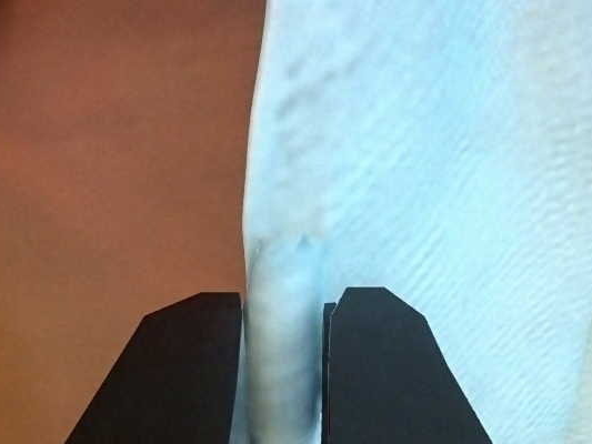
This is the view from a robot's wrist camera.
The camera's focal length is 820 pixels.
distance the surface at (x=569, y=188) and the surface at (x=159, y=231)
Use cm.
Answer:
about 8.4cm
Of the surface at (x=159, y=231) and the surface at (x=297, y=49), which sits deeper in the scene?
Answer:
the surface at (x=159, y=231)
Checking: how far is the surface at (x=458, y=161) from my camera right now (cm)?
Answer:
about 12.4cm
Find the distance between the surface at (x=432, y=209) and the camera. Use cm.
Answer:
about 12.3cm
